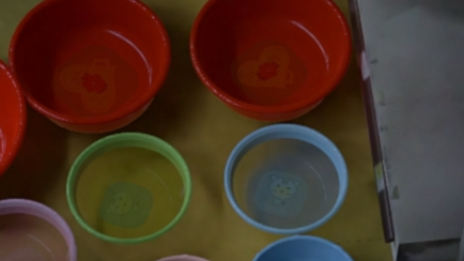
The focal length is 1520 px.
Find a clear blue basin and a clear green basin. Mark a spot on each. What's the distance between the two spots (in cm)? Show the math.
Clear blue basin: pixel (299, 182), depth ≈ 469.8 cm
Clear green basin: pixel (114, 190), depth ≈ 465.9 cm
Gap in the image plane ≈ 56.6 cm
Depth gap = 469.8 - 465.9 = 3.9 cm
Distance = √(gap in the image plane² + depth gap²) = √(56.6² + 3.9²) = 56.7 cm
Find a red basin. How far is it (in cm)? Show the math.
Pixel: (277, 60)
Edges: (190, 54), (351, 54)
Size in the image = 351 - 190 = 161 px
True size ≈ 49.7 cm
Distance from the camera = focal length × true size / size in the image = 1520 × 49.7 / 161 = 469.2 cm
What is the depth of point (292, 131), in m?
4.64
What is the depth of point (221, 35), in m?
4.88
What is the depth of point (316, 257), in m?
4.55
